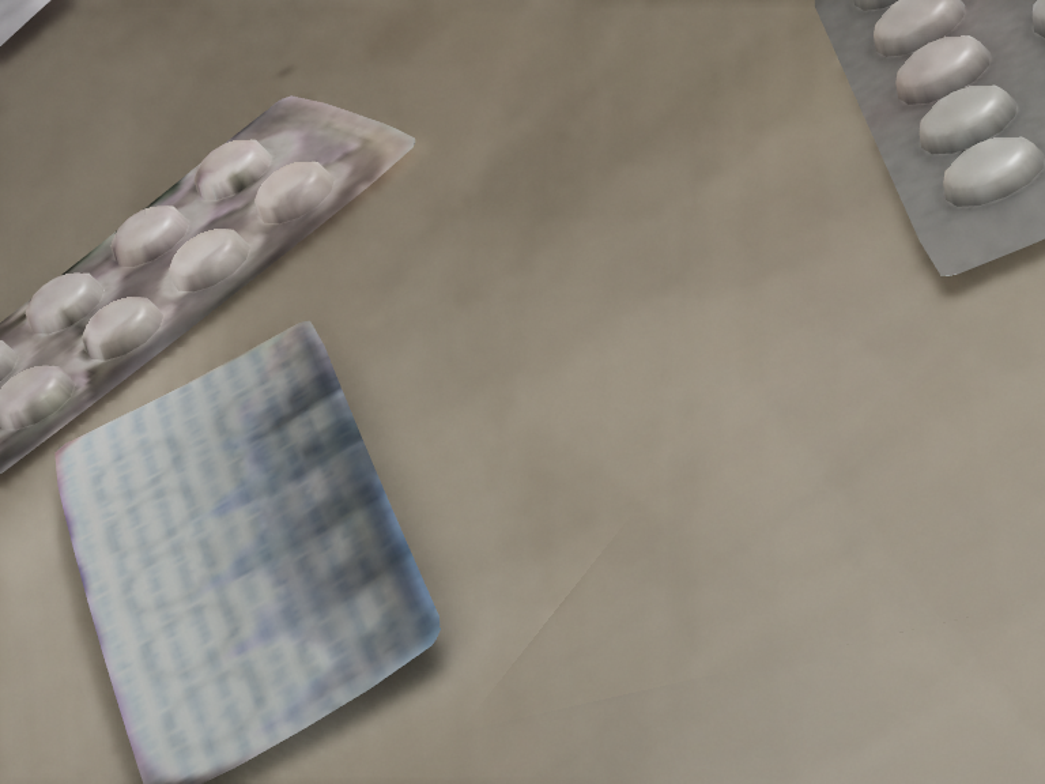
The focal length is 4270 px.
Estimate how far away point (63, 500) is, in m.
0.468
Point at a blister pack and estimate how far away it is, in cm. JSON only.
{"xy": [268, 614], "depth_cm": 43.0}
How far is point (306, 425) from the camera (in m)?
0.458
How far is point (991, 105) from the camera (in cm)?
45.1
